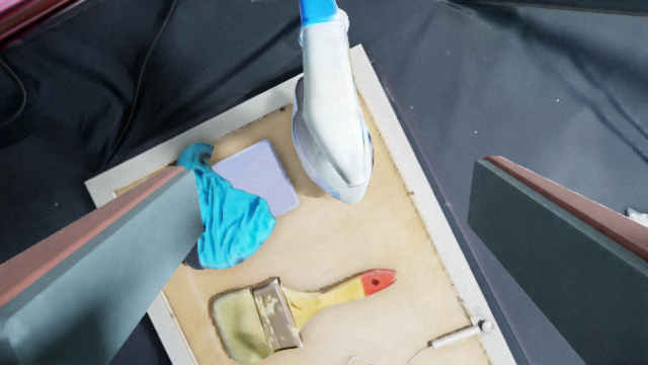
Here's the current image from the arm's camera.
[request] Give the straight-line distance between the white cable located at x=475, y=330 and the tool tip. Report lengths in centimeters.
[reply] Close to 28.7 cm.
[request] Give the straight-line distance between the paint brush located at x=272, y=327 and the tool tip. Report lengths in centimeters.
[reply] Close to 25.4 cm.
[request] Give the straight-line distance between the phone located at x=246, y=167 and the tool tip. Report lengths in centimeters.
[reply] Close to 22.9 cm.
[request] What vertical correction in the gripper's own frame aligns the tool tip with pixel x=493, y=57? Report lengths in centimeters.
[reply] It's 3.9 cm up.
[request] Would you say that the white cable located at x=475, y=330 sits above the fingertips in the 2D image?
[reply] No.
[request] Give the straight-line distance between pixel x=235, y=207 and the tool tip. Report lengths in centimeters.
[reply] Close to 21.9 cm.
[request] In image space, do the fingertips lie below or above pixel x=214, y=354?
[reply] In the picture, the fingertips are above pixel x=214, y=354.
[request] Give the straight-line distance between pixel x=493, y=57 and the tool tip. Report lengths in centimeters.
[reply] Close to 33.8 cm.
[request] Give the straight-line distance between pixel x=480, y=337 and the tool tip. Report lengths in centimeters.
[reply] Close to 30.0 cm.
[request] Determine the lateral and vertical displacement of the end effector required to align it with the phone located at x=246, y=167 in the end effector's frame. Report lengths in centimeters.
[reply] It's 7.9 cm left and 6.0 cm down.
